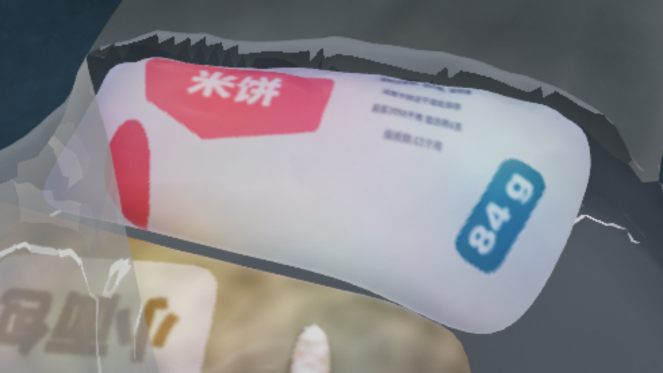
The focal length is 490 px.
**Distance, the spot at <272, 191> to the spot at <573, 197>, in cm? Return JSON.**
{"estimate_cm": 9.5}

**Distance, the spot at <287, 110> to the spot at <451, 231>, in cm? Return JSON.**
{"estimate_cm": 6.3}

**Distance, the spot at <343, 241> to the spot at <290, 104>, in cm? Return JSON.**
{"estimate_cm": 4.7}

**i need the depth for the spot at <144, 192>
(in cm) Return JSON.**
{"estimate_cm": 15.9}

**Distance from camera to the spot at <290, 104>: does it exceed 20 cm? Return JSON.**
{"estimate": false}

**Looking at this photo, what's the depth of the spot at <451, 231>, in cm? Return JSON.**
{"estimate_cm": 14.8}

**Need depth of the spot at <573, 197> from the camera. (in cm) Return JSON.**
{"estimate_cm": 15.9}

